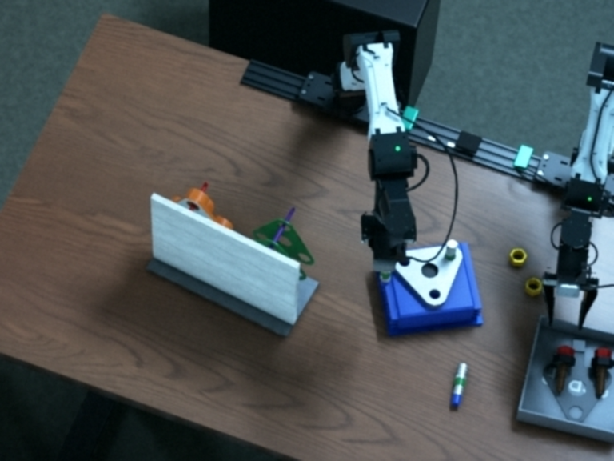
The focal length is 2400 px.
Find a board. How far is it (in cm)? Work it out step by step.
Pixel: (208, 269)
Edges: (152, 227), (306, 304)
Span in the image = √((306 − 152)² + (304 − 227)²) = 172 px
Real span ≈ 33.8 cm
Distance = focal length × real span ÷ span in the image = 2400 × 33.8 ÷ 172 = 471.6 cm
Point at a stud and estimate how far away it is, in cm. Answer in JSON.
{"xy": [461, 367], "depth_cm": 457.1}
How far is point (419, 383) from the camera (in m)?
4.572
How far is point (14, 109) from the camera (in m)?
5.725
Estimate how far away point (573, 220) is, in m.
4.410
